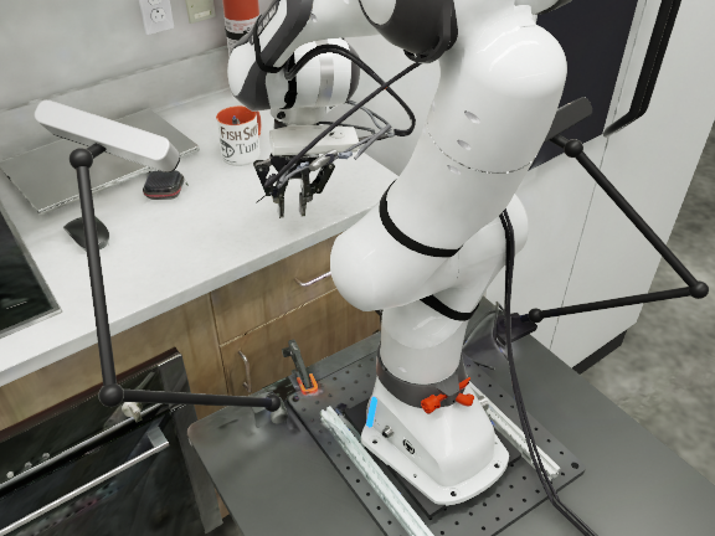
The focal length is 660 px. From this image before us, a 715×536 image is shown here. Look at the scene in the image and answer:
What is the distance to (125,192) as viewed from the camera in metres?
1.30

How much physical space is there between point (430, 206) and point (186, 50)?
110.0 cm

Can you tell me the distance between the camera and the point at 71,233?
1163 millimetres

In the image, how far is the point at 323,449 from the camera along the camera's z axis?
3.299 ft

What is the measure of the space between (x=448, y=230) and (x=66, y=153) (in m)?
1.02

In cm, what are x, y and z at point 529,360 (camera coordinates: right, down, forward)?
(29.5, 15.9, 116.0)

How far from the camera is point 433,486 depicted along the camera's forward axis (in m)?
0.92

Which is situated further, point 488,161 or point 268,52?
point 268,52

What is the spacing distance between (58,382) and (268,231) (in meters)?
0.44

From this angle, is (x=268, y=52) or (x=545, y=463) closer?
(x=268, y=52)

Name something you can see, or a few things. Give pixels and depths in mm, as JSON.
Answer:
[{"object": "white mug", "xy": [247, 134], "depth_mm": 1341}, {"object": "black zipped case", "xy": [174, 184], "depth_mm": 1273}]

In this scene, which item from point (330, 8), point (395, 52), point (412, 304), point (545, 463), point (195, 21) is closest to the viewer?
point (330, 8)

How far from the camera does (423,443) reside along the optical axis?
0.90 m

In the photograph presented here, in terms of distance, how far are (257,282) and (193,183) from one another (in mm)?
273

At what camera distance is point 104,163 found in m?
1.35

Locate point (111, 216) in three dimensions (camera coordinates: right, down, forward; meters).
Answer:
(-0.472, -0.099, 1.245)

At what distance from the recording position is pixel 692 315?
2.30m

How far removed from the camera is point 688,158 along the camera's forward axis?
1.69m
